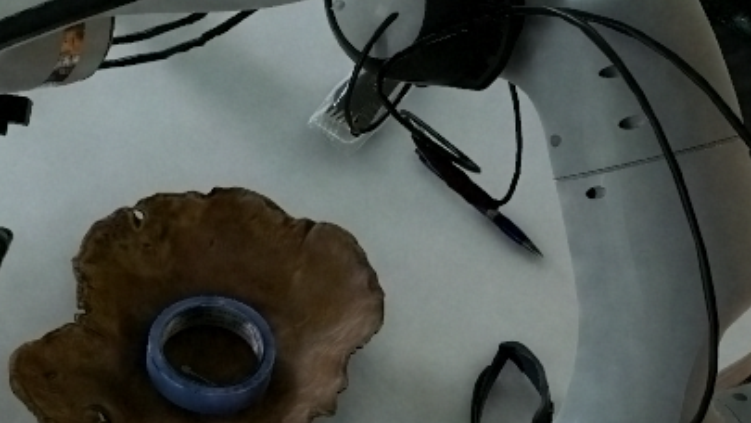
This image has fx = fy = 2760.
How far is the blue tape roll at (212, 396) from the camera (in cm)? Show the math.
Actual span ≈ 9.6 cm
Edges: (146, 355), (274, 355)
Span in the image = 274 − 146 = 128 px
Distance from the camera = focal length × actual span ÷ span in the image = 2760 × 9.6 ÷ 128 = 207.0 cm
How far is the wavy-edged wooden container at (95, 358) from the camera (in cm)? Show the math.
Actual span ≈ 21.7 cm
Edges: (72, 272), (313, 420)
Span in the image = √((313 − 72)² + (420 − 272)²) = 283 px
Distance from the camera = focal length × actual span ÷ span in the image = 2760 × 21.7 ÷ 283 = 211.6 cm
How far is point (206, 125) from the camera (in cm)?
224.3
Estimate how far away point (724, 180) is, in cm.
151.2
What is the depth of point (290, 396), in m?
2.050
